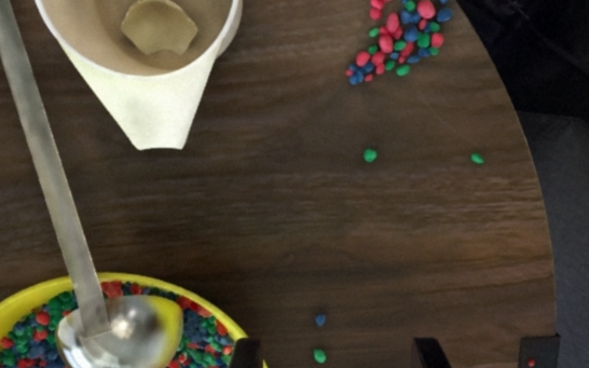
distance from camera to the silver ladle at (106,331)?
=> about 0.277 m
distance from camera to the spot at pixel (222,195)?
=> about 0.353 m
distance from camera to the cream utensil at (144,22)?
=> about 0.312 m
distance from camera to the spot at pixel (139,80)?
=> about 0.242 m
distance from camera to the spot at pixel (440,51)?
=> about 0.345 m
distance from camera to the spot at pixel (491,137)?
=> about 0.358 m
Work out how far the cream utensil at (144,22) is from the silver ladle at (106,331).
=> about 0.159 m
Estimate the distance between the camera and the spot at pixel (367,149).
=> about 0.352 m
